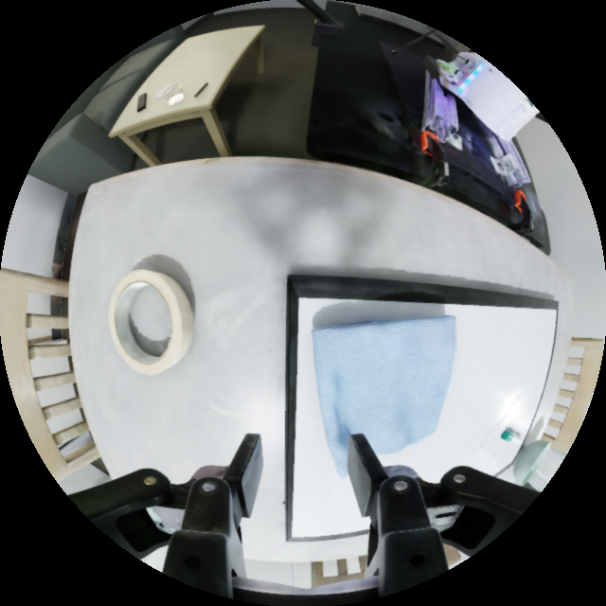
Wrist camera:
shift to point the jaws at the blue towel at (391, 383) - Right: 8 cm / up: 1 cm
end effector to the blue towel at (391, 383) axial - 8 cm
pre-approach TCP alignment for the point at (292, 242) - Left: 1 cm / up: 14 cm
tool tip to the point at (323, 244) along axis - 9 cm
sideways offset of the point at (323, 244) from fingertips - Right: 2 cm
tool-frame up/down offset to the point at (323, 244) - Up: 14 cm
